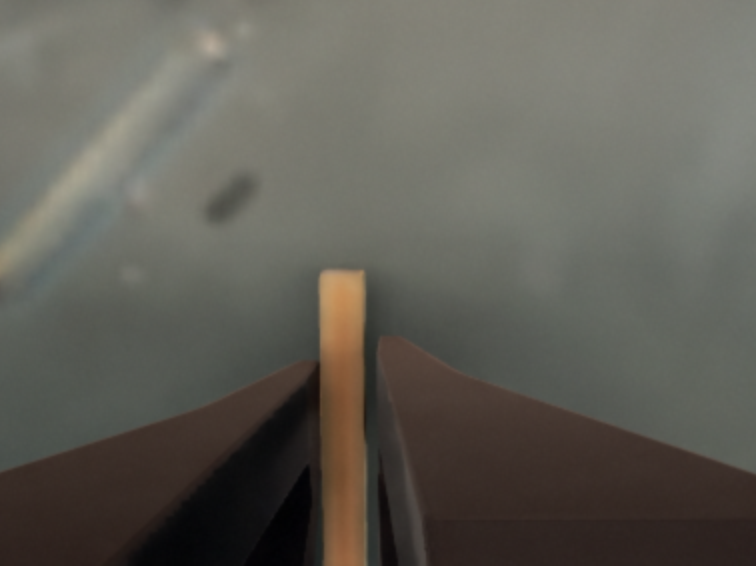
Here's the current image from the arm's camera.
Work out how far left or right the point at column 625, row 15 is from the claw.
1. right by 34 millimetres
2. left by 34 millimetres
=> 1
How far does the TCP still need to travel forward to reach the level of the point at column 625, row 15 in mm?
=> 9 millimetres
